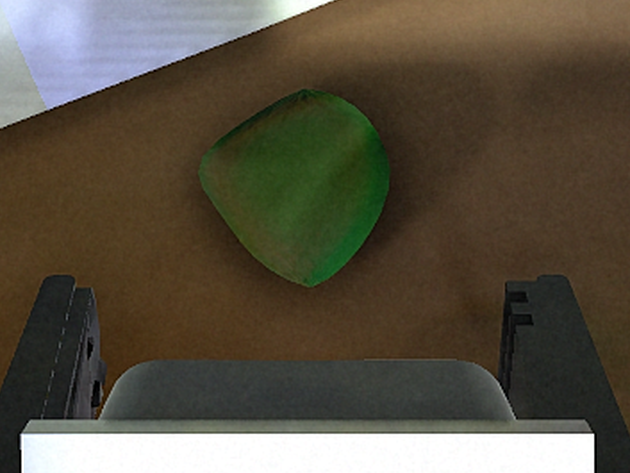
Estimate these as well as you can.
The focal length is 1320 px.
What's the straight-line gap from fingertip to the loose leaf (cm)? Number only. 4.8
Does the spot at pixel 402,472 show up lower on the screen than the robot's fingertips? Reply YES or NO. YES.
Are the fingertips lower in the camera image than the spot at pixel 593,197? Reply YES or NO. YES.
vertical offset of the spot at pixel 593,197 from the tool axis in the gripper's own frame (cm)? down: 1.4
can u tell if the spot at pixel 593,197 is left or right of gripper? right
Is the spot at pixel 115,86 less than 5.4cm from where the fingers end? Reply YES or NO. NO.
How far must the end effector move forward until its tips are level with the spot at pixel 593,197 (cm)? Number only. 4.9
